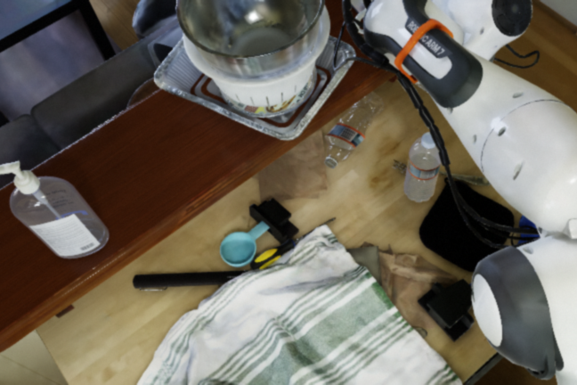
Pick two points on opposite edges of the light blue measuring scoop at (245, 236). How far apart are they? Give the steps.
True span: about 15.8 cm
Edges: (220, 251), (289, 211)
Span in the image = sqrt((289 - 220)^2 + (251 - 211)^2) = 80 px
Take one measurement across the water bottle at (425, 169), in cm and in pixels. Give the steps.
True span: about 6.2 cm
Edges: (407, 167), (438, 172)
Span in the image = sqrt((438 - 407)^2 + (172 - 167)^2) = 31 px
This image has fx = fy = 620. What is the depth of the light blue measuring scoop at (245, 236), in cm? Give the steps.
Depth = focal length * true span / span in the image = 620 * 15.8 / 80 = 122.5 cm
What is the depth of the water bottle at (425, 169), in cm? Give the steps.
Depth = focal length * true span / span in the image = 620 * 6.2 / 31 = 124.0 cm
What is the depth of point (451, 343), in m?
1.146
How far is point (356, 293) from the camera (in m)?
1.162
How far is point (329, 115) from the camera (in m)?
1.232
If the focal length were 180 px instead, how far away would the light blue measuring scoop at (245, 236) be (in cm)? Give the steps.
Depth = focal length * true span / span in the image = 180 * 15.8 / 80 = 35.5 cm
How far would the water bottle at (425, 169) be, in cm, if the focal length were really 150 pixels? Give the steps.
Depth = focal length * true span / span in the image = 150 * 6.2 / 31 = 30.0 cm
